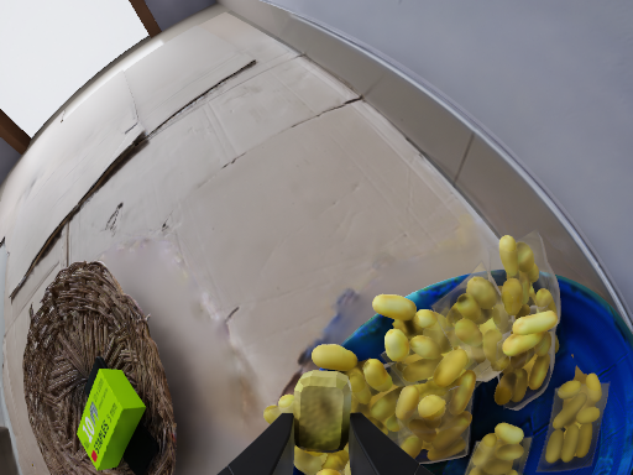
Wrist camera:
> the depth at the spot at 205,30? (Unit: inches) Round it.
~29 in
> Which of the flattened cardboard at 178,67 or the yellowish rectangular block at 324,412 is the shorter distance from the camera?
The yellowish rectangular block
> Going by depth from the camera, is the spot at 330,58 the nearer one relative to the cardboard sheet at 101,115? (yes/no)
Yes
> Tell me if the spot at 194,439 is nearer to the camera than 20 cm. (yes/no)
No
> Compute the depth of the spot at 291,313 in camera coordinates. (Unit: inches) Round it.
~12 in
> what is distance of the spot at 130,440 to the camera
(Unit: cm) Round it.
~23 cm
